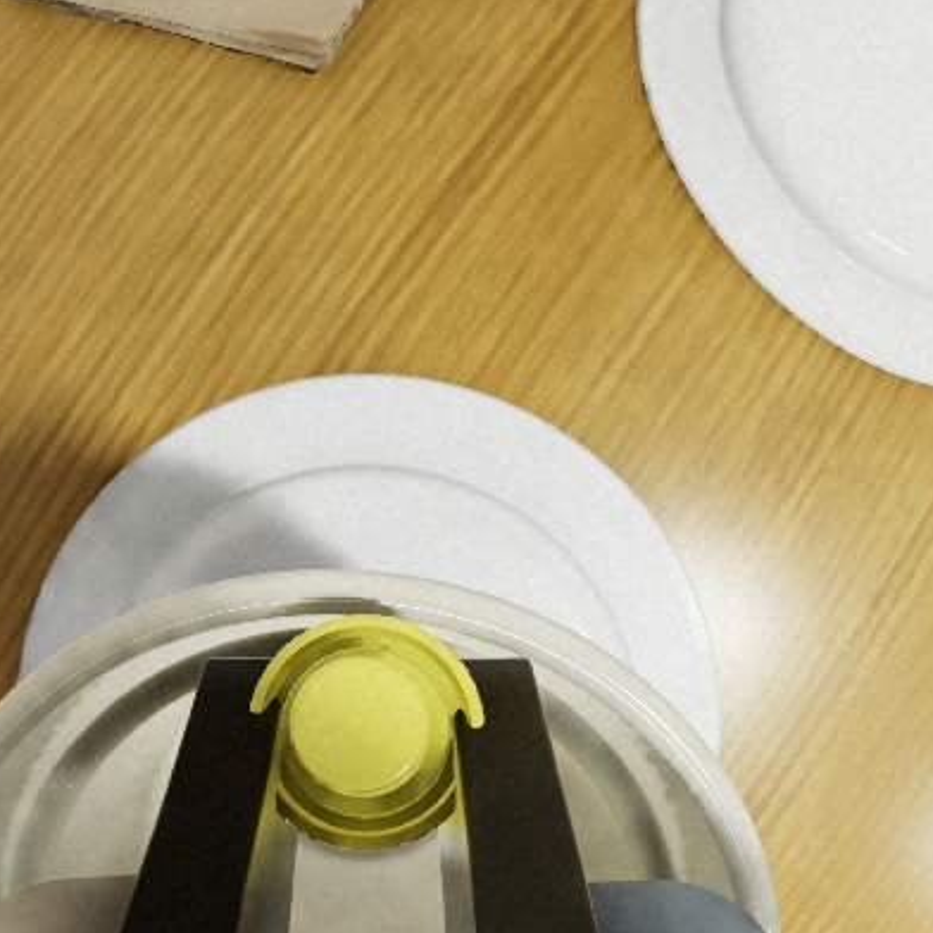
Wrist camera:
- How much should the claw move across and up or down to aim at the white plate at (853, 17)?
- The move is 13.7 cm right and 10.3 cm up.
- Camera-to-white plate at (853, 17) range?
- Close to 21.8 cm.
